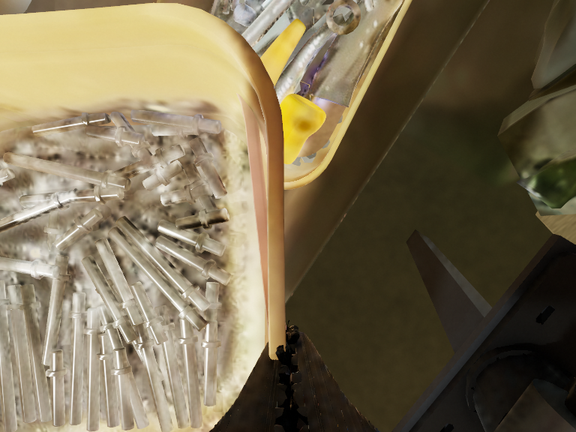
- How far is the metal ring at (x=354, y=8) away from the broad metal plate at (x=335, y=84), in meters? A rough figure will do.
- It comes to 0.05 meters.
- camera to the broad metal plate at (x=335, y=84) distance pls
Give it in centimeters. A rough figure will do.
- The broad metal plate at (x=335, y=84) sits about 25 centimeters away.
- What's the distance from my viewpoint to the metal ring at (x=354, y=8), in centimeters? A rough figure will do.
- About 24 centimeters.
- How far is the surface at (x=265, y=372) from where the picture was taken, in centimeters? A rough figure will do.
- The camera is 7 centimeters from the surface at (x=265, y=372).
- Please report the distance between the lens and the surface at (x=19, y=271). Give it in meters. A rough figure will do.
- Its depth is about 0.14 meters.
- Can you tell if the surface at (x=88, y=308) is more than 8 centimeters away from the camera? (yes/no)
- Yes
